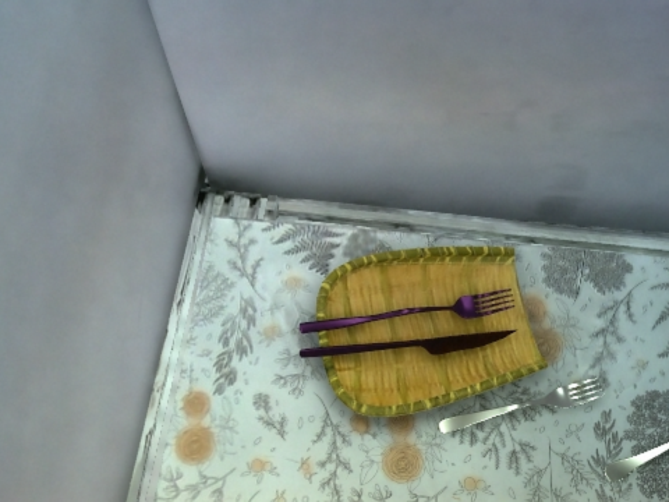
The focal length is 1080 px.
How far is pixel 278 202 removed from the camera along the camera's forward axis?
47.05 inches

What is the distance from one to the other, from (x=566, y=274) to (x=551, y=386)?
12.3cm

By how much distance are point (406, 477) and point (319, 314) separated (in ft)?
0.583

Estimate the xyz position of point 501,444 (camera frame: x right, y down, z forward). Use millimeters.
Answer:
(158, 184, 1034)

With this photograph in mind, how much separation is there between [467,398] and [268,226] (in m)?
0.280

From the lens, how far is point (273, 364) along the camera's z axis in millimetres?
1084

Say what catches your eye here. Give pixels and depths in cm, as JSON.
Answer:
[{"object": "dark purple knife", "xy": [449, 345], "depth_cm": 105.8}, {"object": "dark purple fork", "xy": [464, 308], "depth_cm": 107.8}, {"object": "silver fork", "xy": [449, 424], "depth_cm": 104.1}]

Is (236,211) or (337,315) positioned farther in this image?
(236,211)

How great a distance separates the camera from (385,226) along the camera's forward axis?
1175 millimetres

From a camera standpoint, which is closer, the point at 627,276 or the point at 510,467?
the point at 510,467

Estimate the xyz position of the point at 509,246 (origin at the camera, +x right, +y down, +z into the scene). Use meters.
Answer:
(0.181, -0.005, 1.127)

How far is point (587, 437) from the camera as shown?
1.032m

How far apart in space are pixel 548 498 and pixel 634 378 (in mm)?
148

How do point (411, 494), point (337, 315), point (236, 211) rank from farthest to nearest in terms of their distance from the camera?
point (236, 211), point (337, 315), point (411, 494)

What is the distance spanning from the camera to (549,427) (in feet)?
3.407

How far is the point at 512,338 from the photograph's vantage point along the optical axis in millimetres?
1059

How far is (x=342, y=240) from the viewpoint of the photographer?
114.1cm

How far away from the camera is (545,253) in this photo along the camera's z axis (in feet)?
3.676
